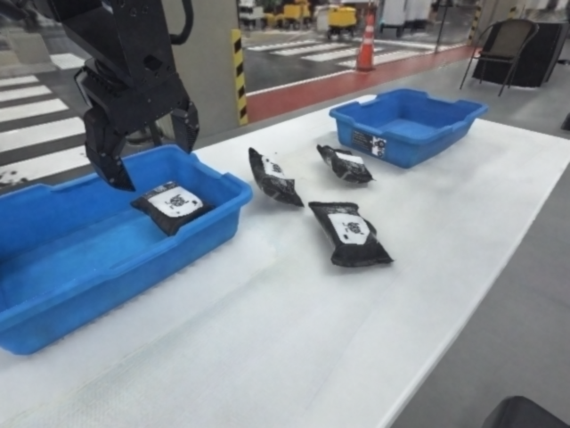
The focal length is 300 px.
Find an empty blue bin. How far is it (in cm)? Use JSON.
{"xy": [407, 132], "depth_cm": 76.2}
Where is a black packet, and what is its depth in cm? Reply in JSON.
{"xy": [264, 166], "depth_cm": 51.7}
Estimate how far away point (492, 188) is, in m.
0.55
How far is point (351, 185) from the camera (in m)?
0.56
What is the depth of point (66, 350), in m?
0.30
